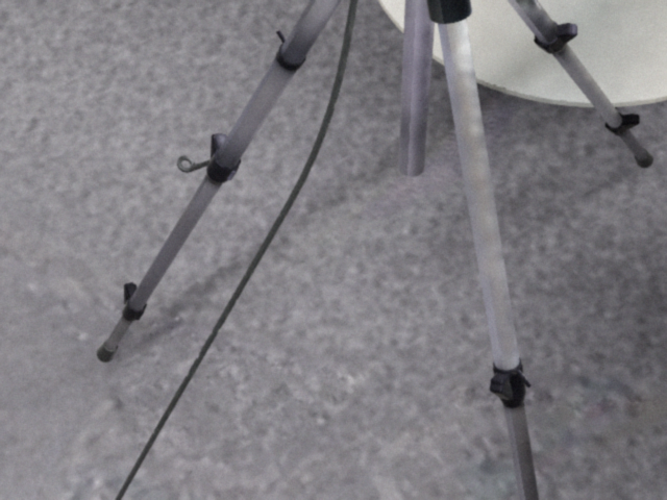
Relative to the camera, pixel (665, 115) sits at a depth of 6.4 feet.
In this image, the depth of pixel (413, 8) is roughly 3.5 feet.
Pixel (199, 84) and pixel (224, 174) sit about 2.4 feet from each other.
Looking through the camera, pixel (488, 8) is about 6.7 feet away.
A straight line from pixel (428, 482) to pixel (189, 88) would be 2.3 feet long.
